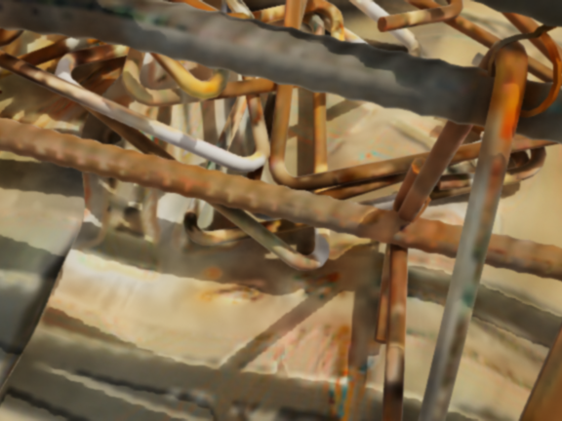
- Which one is farther, camera-wise: the point at x=550, y=249 or the bent metal stirrup at x=219, y=234?
- the bent metal stirrup at x=219, y=234
- Between the point at x=503, y=84 and the point at x=560, y=341, which is nearer the lens?
- the point at x=560, y=341
- Work out how far the point at x=253, y=23 is from the camera's viewpoint.
- 0.118 meters
